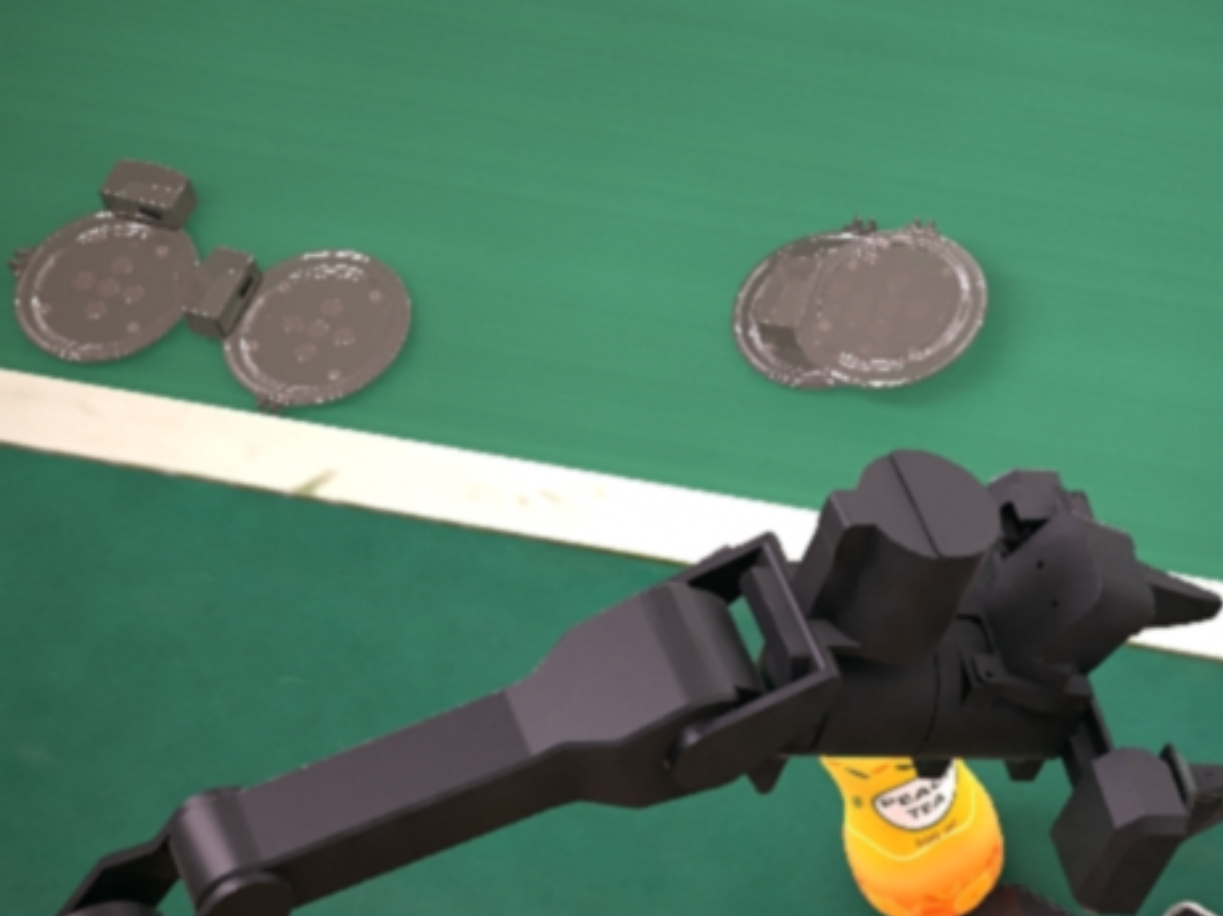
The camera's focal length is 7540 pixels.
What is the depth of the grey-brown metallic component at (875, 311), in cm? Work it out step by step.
True size: about 10.7 cm
Opposite edges: (765, 343), (984, 280)
Size in the image = sqrt((984 - 765)^2 + (343 - 280)^2) = 228 px
Depth = focal length * true size / size in the image = 7540 * 10.7 / 228 = 353.9 cm
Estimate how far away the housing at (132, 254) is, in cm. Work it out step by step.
True size: about 10.7 cm
Opposite edges: (31, 341), (198, 200)
Size in the image = sqrt((198 - 31)^2 + (341 - 200)^2) = 219 px
Depth = focal length * true size / size in the image = 7540 * 10.7 / 219 = 368.4 cm
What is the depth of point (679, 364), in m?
3.519
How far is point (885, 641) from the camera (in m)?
2.872
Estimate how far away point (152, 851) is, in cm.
288.1
